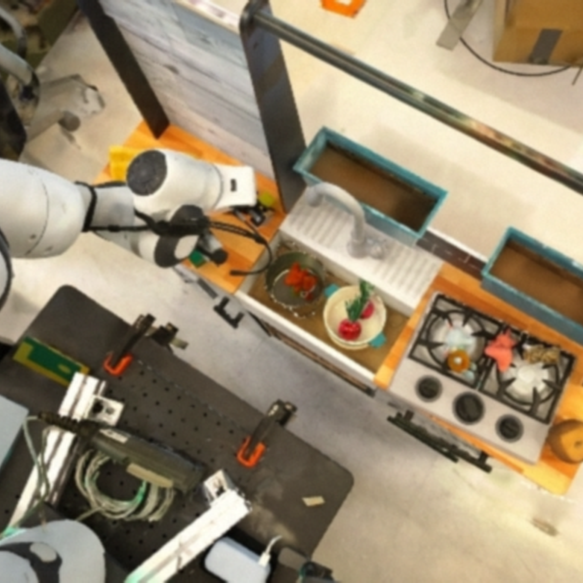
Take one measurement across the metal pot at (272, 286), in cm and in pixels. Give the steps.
Actual size ~ 13.5 cm
Edge pixels: (280, 311), (309, 253)
Apparent size = sqrt((309 - 280)**2 + (311 - 253)**2) = 65 px
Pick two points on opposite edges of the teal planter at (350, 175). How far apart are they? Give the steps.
Actual size ~ 25.9 cm
Edge pixels: (305, 150), (431, 221)
Apparent size = sqrt((431 - 305)**2 + (221 - 150)**2) = 145 px
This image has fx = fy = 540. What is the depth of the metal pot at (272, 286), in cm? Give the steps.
Depth = focal length * actual size / apparent size = 540 * 13.5 / 65 = 112.2 cm
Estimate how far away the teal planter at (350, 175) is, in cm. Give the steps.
Depth = focal length * actual size / apparent size = 540 * 25.9 / 145 = 96.5 cm
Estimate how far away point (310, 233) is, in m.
1.115
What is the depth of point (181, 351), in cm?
164.5
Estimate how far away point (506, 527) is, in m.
1.484
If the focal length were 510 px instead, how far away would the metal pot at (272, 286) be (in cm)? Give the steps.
Depth = focal length * actual size / apparent size = 510 * 13.5 / 65 = 105.9 cm
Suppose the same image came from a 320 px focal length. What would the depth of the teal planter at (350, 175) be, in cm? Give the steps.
Depth = focal length * actual size / apparent size = 320 * 25.9 / 145 = 57.2 cm
